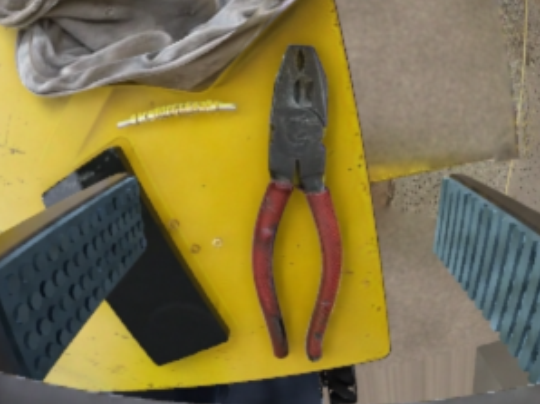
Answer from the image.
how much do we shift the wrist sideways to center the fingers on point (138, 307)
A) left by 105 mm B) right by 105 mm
A
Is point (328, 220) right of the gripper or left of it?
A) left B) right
B
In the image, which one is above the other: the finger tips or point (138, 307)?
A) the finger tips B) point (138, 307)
A
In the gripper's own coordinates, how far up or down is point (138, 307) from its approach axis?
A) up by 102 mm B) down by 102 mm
B
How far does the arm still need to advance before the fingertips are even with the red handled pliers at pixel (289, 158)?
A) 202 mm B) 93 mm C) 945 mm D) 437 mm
B
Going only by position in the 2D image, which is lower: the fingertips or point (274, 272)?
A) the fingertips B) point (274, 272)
B
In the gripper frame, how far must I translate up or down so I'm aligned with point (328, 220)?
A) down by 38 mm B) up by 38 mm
A
